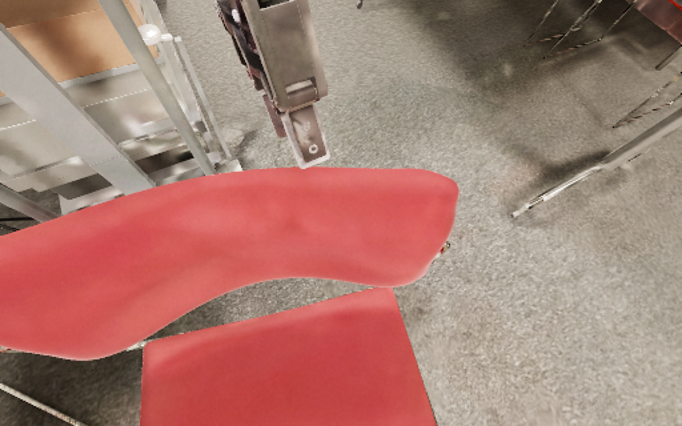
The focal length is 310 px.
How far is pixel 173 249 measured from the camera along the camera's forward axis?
0.307m

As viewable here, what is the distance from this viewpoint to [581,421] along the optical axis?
89.8 cm

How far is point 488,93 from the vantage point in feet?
4.647

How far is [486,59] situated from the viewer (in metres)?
1.513

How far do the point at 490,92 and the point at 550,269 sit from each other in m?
0.826

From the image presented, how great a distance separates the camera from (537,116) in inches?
54.40

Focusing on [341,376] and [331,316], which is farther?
[331,316]

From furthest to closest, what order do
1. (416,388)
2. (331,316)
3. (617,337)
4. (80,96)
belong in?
(617,337) > (80,96) > (331,316) > (416,388)

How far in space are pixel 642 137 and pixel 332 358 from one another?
3.748ft

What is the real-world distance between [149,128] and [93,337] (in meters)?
0.696

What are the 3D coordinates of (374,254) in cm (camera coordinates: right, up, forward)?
(4.0, -4.9, 36.0)

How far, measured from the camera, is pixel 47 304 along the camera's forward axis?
269mm

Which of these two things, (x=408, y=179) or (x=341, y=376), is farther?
(x=341, y=376)

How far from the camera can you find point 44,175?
0.819 m

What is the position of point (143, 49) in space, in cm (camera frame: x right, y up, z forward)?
(-36.5, 30.1, 57.1)

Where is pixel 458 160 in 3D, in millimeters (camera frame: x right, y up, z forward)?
(476, 213, 1249)

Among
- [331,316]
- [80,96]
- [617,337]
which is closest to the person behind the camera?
[331,316]

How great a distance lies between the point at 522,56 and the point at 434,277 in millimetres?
1263

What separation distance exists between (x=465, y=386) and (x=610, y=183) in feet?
3.380

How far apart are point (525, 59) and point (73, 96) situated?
181.1 centimetres

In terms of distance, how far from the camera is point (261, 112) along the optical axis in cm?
127.3

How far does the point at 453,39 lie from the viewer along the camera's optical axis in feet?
5.104

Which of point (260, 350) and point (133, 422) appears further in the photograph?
point (133, 422)
